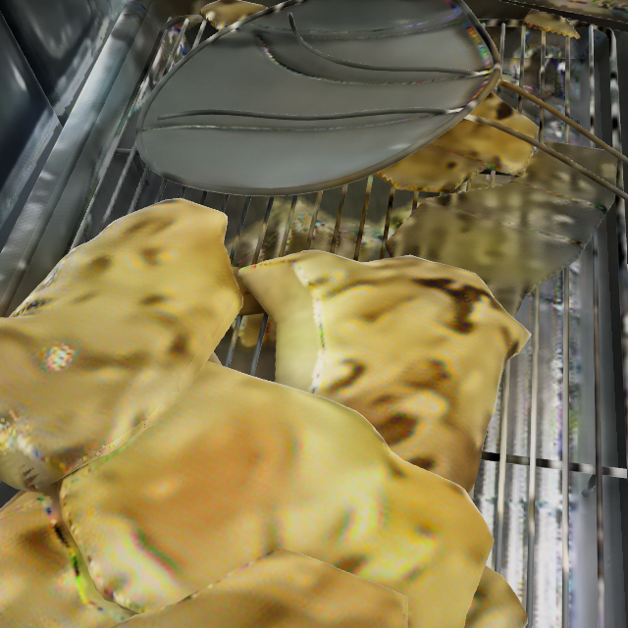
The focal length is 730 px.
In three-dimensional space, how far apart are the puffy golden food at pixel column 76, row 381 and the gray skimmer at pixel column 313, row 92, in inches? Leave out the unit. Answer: 7.7
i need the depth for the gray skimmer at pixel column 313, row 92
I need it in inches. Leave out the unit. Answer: 13.5
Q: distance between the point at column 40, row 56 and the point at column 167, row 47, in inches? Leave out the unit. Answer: 3.0
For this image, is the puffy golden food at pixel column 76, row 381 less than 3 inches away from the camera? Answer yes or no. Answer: no
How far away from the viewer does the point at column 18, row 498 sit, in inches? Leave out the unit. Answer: 8.8
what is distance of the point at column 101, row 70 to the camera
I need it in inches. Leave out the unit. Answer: 14.7
